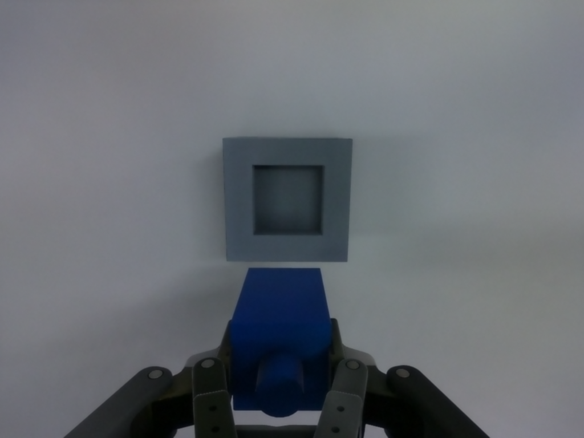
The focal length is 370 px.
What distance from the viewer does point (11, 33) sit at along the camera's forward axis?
0.32 m

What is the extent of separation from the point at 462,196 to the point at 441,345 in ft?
0.51

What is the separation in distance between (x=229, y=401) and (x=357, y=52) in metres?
0.29

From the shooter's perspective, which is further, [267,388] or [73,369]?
[73,369]

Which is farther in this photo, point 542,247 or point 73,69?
point 542,247

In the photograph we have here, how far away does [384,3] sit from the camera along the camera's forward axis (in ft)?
1.02

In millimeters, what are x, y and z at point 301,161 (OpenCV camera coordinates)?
(7, -40, 262)

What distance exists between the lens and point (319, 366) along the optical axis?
6.60 inches

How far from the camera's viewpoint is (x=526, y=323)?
1.244 ft

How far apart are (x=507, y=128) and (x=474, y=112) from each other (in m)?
0.03

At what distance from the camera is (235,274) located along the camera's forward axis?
1.202 feet

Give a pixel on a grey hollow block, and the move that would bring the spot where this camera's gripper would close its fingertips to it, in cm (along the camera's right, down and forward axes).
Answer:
[295,215], offset (0.8, -6.3, 9.2)

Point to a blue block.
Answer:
(290,317)

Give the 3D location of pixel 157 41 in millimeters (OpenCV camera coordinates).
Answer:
(-114, -151, 319)

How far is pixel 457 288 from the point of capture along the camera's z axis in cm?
37.1

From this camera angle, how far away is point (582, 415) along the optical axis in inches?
15.91

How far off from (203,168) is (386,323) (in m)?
0.23

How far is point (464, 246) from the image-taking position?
1.183 ft
